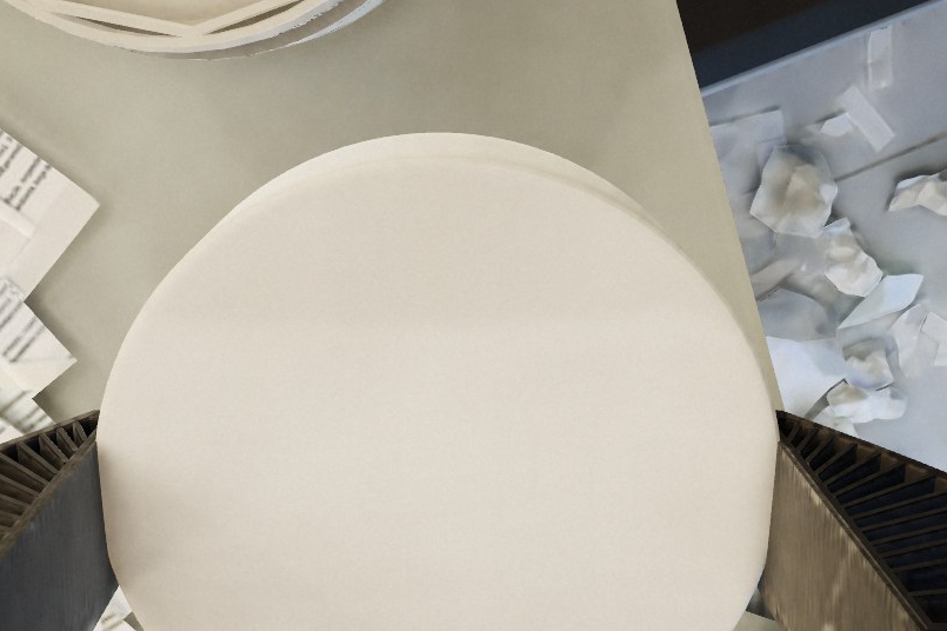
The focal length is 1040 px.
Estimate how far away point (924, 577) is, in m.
0.117
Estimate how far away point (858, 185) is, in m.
1.021
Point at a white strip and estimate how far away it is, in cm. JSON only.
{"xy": [875, 59], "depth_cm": 98.3}
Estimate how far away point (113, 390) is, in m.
0.148
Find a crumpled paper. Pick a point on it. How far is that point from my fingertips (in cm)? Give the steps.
Where the fingertips would meet: pixel (439, 427), depth ≈ 18.8 cm
Crumpled paper: pixel (811, 193), depth ≈ 97.6 cm
Forward = object depth - fingertip depth = 97.6 - 18.8 = 78.8 cm
Right of the fingertips ≈ 34.1 cm
Down from the fingertips ≈ -13.9 cm
Distance = √(forward² + right² + down²) = √(78.8² + 34.1² + (-13.9)²) = 87.0 cm
